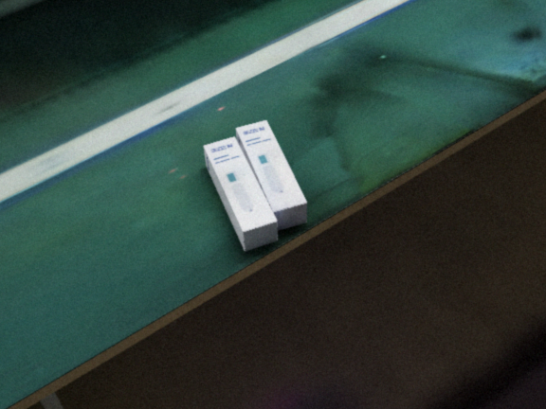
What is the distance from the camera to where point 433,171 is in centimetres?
209.6

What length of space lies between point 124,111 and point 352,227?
913 mm

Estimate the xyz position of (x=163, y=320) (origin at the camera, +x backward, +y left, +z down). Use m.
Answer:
(-0.965, 0.144, 0.153)

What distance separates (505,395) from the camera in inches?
65.27

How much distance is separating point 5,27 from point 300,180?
2.238ft

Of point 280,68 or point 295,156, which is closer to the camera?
point 295,156

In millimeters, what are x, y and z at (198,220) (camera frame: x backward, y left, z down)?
(-1055, 107, 22)

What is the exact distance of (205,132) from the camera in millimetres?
1172

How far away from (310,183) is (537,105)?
4.613 feet

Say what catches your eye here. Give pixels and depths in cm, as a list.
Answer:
- long white carton (275,162): 106.2 cm

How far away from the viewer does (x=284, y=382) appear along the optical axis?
1.690m

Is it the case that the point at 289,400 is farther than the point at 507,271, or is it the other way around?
the point at 507,271

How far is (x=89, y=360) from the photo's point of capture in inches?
36.21

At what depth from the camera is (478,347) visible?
1735 millimetres

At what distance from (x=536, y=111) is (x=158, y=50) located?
136.0cm

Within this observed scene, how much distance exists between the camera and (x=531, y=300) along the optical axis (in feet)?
5.953

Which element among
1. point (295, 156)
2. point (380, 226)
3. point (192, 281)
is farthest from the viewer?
point (380, 226)

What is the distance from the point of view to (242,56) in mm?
1297
